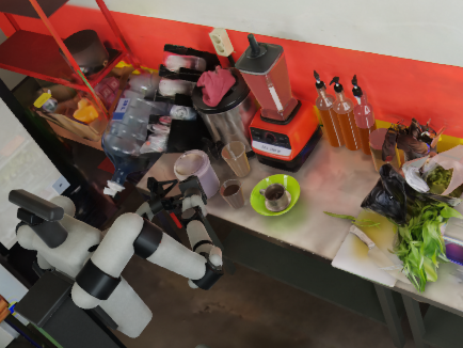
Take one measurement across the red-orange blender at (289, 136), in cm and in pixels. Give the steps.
True size: about 26.7 cm
Opposite edges: (251, 143), (322, 131)
Size in pixels = sqrt((322 - 251)^2 + (143 - 131)^2) = 72 px
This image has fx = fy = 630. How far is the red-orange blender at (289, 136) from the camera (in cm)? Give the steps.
Distance from the camera = focal length * true size / size in pixels = 630 * 26.7 / 72 = 233.6 cm
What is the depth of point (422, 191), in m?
1.855
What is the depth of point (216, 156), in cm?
234.2
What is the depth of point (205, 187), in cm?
225.6
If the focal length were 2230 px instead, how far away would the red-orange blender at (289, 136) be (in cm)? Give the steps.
Distance from the camera = focal length * true size / size in pixels = 2230 * 26.7 / 72 = 827.0 cm
